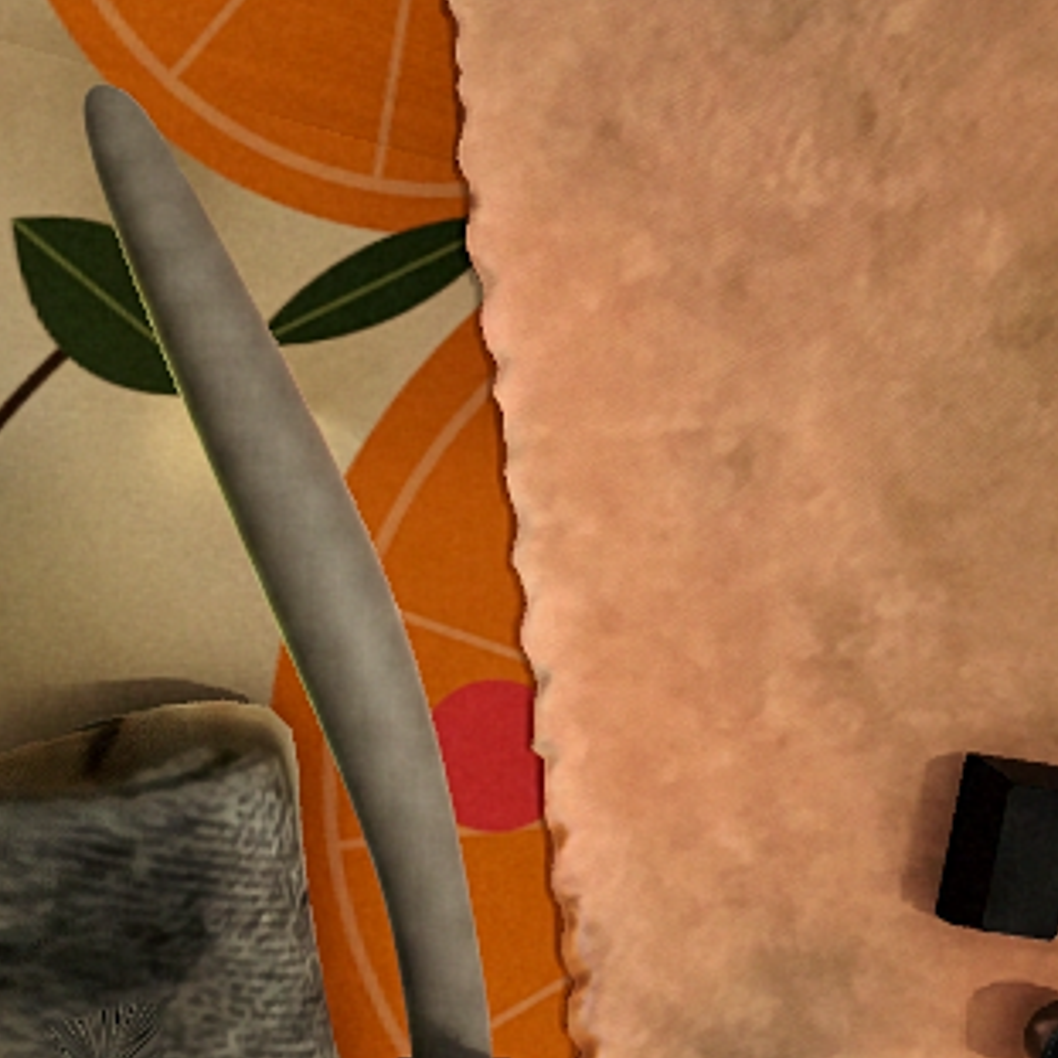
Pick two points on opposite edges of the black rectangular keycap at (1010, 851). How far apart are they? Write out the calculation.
True size ≈ 3.1 cm
Endpoints: (995, 931), (1029, 762)
Size in the image = sqrt((1029 - 995)^2 + (931 - 762)^2) = 172 px
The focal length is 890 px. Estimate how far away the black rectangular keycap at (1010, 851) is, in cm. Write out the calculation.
Depth = focal length * true size / size in the image = 890 * 3.1 / 172 = 16.0 cm
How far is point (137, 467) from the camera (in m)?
0.167
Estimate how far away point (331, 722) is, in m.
0.091
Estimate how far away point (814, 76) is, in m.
0.159
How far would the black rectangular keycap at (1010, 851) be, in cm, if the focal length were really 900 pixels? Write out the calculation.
Depth = focal length * true size / size in the image = 900 * 3.1 / 172 = 16.2 cm
